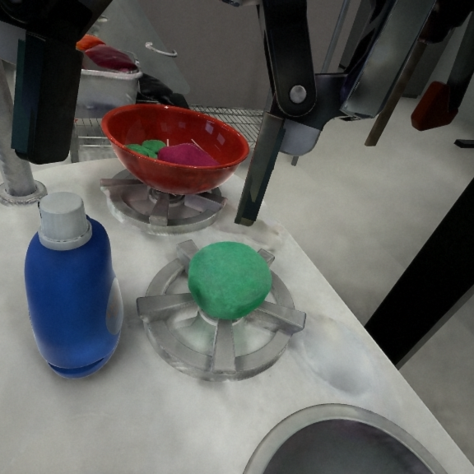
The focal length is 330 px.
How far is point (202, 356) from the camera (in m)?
0.245
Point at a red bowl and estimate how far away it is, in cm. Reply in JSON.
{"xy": [177, 123], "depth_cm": 43.0}
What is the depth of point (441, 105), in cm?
41.3
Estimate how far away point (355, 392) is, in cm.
26.6
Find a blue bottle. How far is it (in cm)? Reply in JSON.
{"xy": [81, 318], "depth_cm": 18.8}
